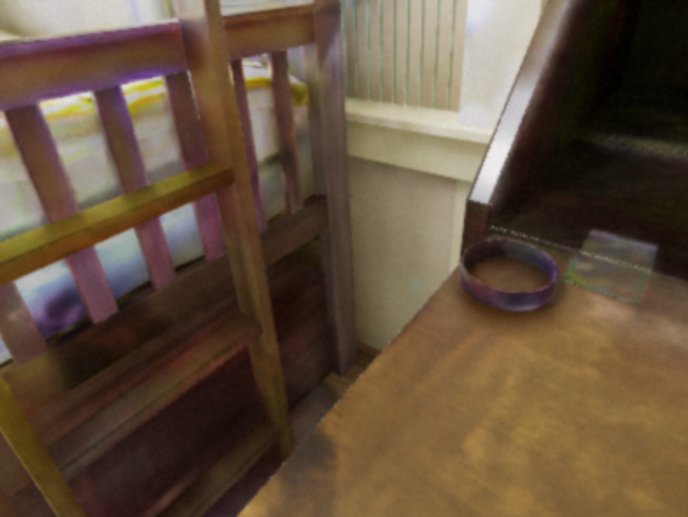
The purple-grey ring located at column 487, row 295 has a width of 6 centimetres.
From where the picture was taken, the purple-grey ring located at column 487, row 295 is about 26 centimetres away.
